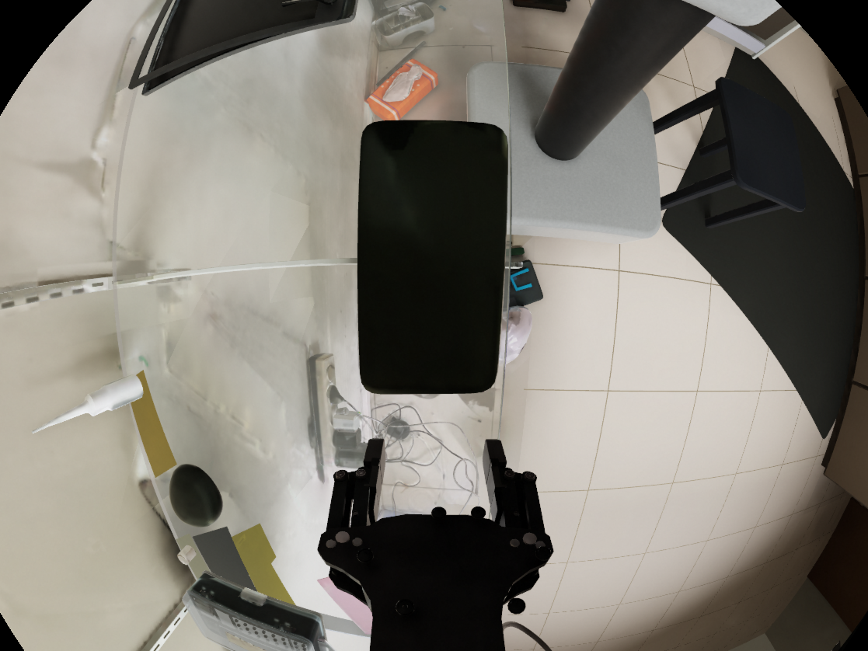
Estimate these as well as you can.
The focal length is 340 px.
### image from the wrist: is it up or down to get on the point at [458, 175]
up

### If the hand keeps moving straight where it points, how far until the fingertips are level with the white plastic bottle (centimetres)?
roughly 3.9 centimeters

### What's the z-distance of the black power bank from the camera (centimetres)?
roughly 17.8 centimeters

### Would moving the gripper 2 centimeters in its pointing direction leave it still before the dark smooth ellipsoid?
no

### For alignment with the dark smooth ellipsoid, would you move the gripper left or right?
left

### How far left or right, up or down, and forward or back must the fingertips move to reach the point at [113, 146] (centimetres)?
left by 31.3 centimeters, up by 23.0 centimeters, forward by 12.2 centimeters

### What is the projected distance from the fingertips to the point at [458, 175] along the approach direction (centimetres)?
roughly 5.3 centimeters

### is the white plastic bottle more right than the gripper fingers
no

